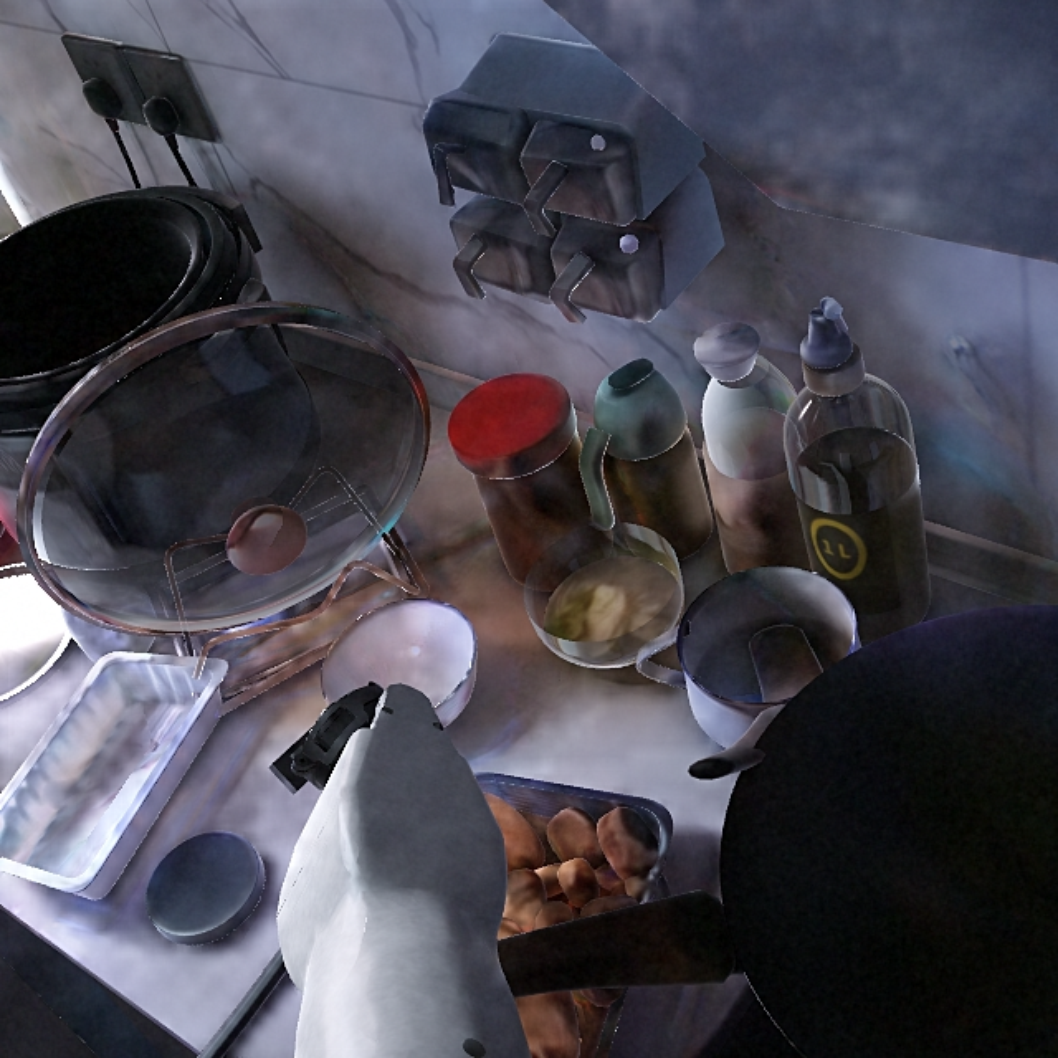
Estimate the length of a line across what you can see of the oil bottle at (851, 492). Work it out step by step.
True size ≈ 8.6 cm
Edge pixels: (796, 502), (918, 481)
Apparent size = √((918 - 796)² + (502 - 481)²) = 124 px
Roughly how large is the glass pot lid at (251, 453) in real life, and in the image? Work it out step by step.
True size ≈ 33.1 cm
Edge pixels: (26, 566), (416, 371)
Apparent size = √((416 - 26)² + (566 - 371)²) = 436 px
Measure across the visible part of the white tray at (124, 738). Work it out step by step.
True size ≈ 21.6 cm
Edge pixels: (31, 880), (174, 656)
Apparent size = √((174 - 31)² + (880 - 656)²) = 266 px
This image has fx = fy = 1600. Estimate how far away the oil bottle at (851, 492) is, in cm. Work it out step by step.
Depth = focal length × true size / apparent size = 1600 × 8.6 / 124 = 111.0 cm
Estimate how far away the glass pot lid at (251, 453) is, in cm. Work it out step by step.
Depth = focal length × true size / apparent size = 1600 × 33.1 / 436 = 121.5 cm
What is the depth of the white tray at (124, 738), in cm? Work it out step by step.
Depth = focal length × true size / apparent size = 1600 × 21.6 / 266 = 129.9 cm
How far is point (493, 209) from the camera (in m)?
1.161
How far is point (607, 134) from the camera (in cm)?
103.7
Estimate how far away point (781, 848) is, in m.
0.951
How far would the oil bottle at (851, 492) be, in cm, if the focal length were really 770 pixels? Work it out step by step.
Depth = focal length × true size / apparent size = 770 × 8.6 / 124 = 53.4 cm
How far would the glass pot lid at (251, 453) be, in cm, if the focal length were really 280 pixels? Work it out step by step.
Depth = focal length × true size / apparent size = 280 × 33.1 / 436 = 21.3 cm
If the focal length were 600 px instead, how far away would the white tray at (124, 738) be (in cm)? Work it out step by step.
Depth = focal length × true size / apparent size = 600 × 21.6 / 266 = 48.7 cm
